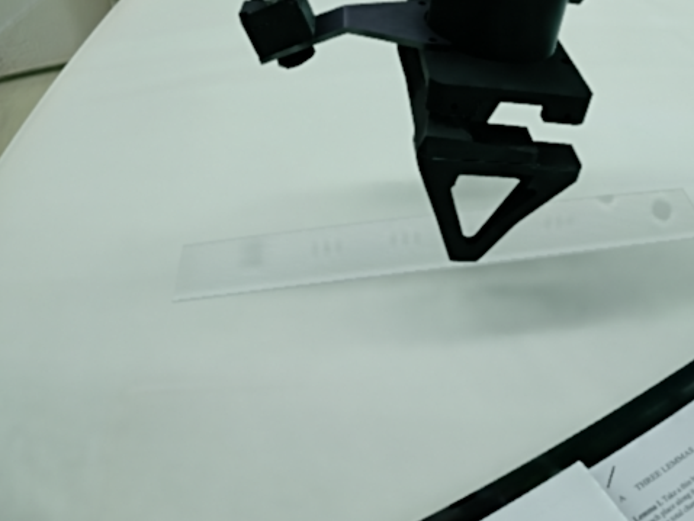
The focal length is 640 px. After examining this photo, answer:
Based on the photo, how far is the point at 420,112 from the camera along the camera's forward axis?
246 mm

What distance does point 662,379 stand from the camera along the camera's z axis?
257 mm

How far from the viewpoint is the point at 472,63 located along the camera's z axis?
23.6 cm

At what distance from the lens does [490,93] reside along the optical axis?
224mm

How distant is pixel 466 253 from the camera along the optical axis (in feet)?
0.969

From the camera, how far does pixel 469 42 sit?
237 mm

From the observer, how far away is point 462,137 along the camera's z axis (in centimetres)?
23.0

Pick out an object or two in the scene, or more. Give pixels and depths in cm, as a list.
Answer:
- clear ruler (283, 270): 33.7 cm

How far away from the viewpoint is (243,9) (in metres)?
0.246
